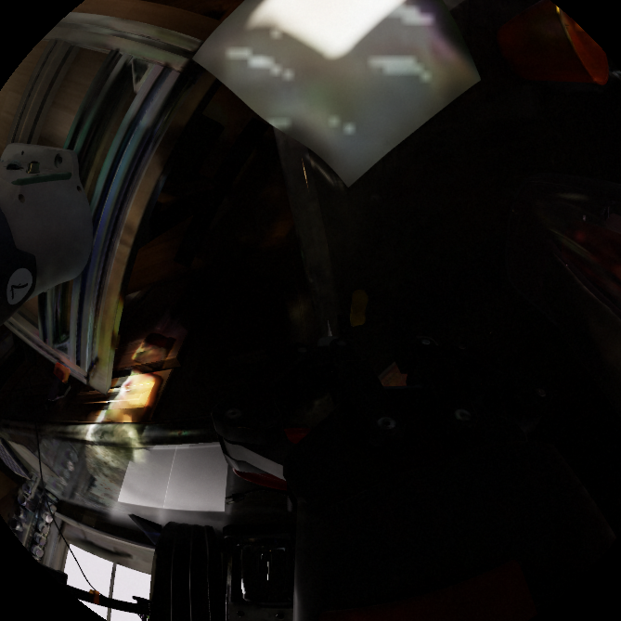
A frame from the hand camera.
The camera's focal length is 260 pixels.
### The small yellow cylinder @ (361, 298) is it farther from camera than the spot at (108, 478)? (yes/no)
No.

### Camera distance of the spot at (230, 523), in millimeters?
471 mm.

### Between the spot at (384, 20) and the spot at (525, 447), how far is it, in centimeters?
23.6 cm.

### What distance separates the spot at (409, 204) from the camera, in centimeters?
17.1 cm.

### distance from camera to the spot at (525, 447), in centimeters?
3.3 cm.

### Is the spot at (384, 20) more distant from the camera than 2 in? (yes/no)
Yes.

